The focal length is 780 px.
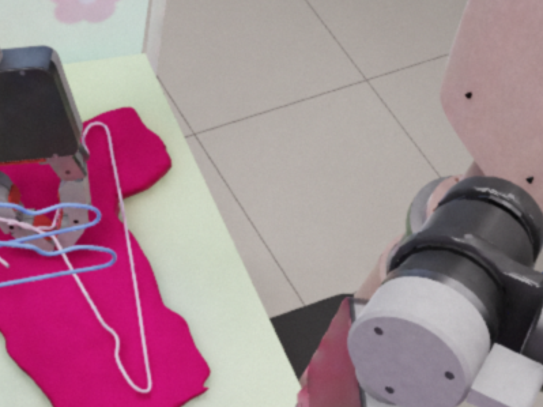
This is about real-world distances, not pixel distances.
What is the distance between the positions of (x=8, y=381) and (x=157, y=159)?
36.9 centimetres

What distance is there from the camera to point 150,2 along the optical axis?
7.859 feet

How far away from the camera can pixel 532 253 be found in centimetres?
38.6

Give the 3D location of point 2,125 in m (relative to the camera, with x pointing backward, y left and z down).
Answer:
(-0.826, 0.278, -0.078)

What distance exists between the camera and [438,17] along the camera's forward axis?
266.9cm

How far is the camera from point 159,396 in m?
0.919

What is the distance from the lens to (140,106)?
1.193 meters

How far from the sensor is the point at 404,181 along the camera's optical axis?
2221mm

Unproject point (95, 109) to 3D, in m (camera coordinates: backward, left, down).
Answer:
(-1.171, 0.257, -0.135)

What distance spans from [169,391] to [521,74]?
0.540 meters

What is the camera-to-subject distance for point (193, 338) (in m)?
0.996

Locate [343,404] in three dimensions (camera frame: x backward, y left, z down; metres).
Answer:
(-0.536, -0.051, 0.142)

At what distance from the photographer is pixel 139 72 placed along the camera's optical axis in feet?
4.038

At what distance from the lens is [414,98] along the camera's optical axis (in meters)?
2.421
